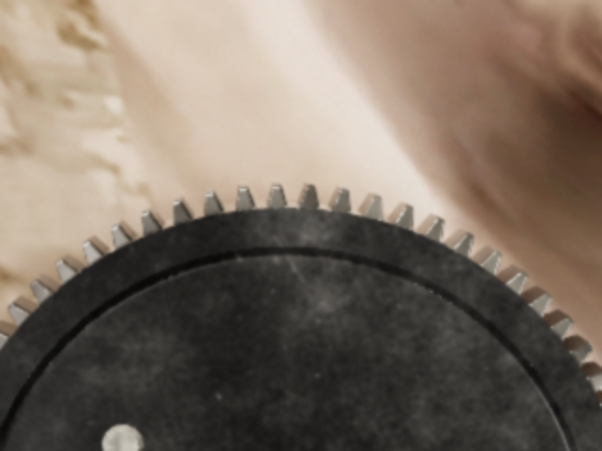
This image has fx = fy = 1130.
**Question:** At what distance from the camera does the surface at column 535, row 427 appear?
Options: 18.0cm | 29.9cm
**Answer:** 18.0cm

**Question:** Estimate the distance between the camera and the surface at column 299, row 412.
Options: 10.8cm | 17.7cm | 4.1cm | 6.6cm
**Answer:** 17.7cm

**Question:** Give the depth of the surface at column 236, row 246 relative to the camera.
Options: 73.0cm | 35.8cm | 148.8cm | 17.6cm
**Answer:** 17.6cm

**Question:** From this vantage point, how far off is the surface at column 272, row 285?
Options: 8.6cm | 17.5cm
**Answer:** 17.5cm

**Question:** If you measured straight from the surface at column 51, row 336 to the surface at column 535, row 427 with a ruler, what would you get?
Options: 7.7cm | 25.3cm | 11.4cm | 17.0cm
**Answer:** 7.7cm

